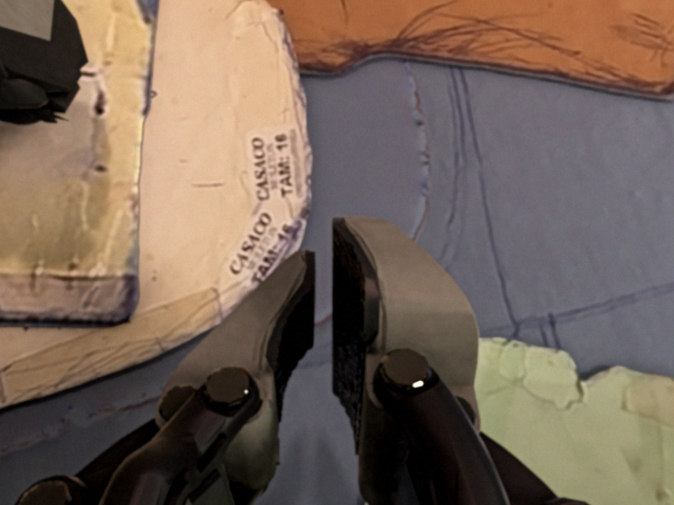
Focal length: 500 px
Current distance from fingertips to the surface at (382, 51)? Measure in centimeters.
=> 13.1
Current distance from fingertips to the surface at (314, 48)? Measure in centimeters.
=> 13.1
